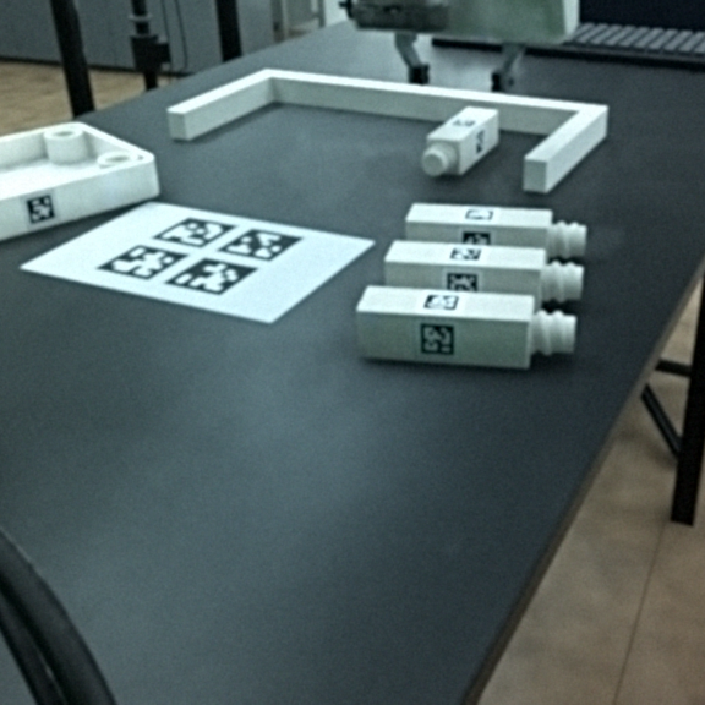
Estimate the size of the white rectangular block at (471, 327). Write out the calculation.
Physical span ≈ 12.5 cm
Opposite edges: (357, 320), (573, 335)
Span in pixels = √((573 - 357)² + (335 - 320)²) = 217 px
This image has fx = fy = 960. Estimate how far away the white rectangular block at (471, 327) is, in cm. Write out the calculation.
Distance = focal length · physical span / span in pixels = 960 · 12.5 / 217 = 55.3 cm
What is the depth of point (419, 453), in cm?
48.4
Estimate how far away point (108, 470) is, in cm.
47.3
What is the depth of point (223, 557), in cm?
41.8
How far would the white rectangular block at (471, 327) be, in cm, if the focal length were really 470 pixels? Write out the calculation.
Distance = focal length · physical span / span in pixels = 470 · 12.5 / 217 = 27.1 cm
